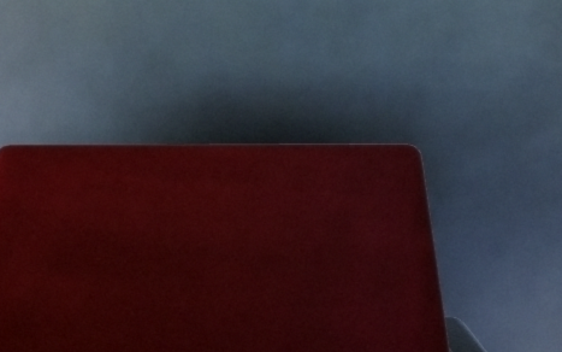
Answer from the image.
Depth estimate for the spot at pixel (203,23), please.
142 mm
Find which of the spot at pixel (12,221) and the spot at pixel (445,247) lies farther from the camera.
the spot at pixel (445,247)
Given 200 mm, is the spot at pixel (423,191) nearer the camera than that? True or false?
true
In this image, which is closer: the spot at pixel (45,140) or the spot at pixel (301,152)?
the spot at pixel (301,152)
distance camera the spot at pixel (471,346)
107 mm
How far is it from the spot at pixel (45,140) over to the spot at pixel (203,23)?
32 mm
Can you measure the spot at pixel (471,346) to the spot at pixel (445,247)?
54 mm
